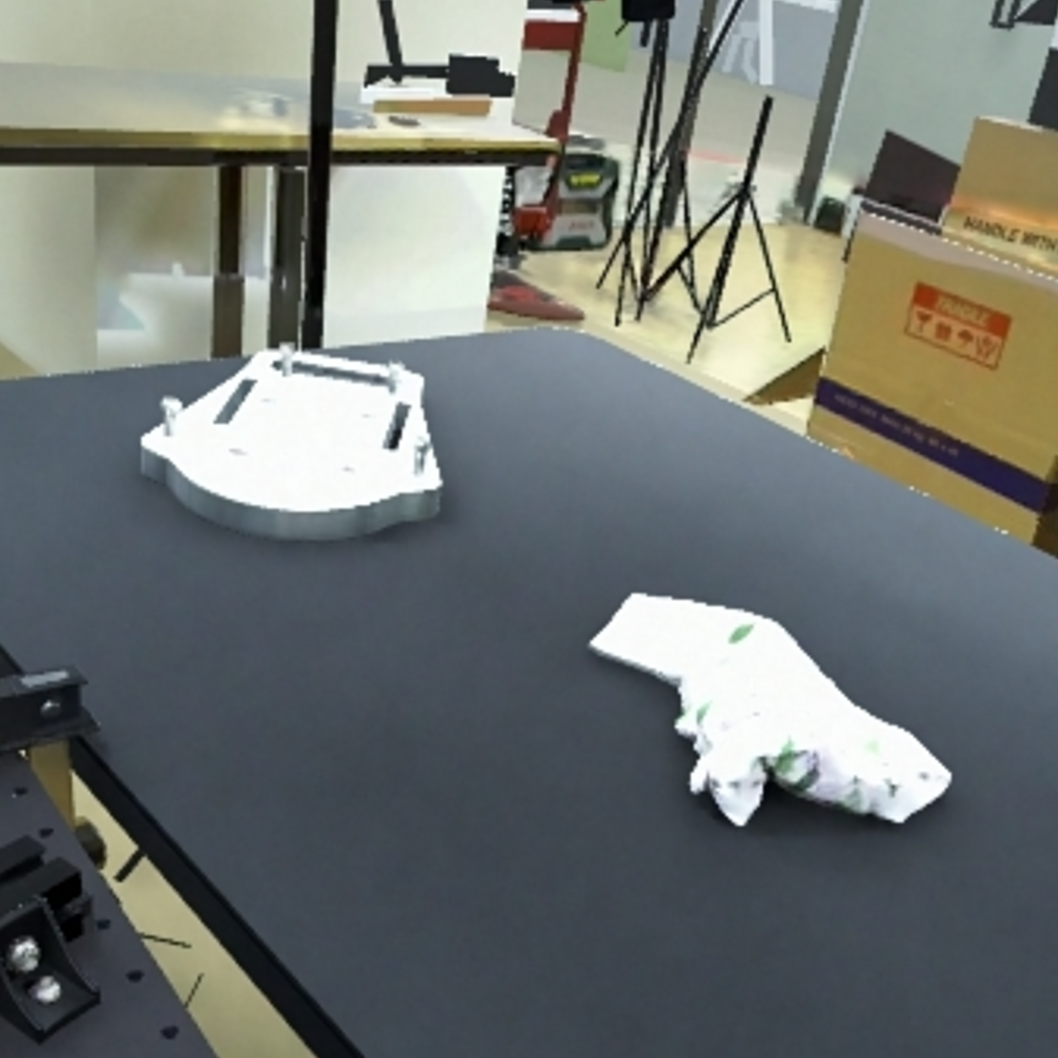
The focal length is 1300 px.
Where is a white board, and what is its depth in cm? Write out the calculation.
Position in the image: (331, 415)
Endpoints: (142, 442), (430, 442)
Size in pixels = 430 - 142 = 288 px
Physical size ≈ 18.1 cm
Depth = focal length × physical size / size in pixels = 1300 × 18.1 / 288 = 81.7 cm
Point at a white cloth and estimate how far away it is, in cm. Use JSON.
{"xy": [739, 657], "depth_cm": 68.3}
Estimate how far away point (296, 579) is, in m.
0.738
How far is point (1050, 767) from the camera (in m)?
0.699
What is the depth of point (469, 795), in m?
0.591
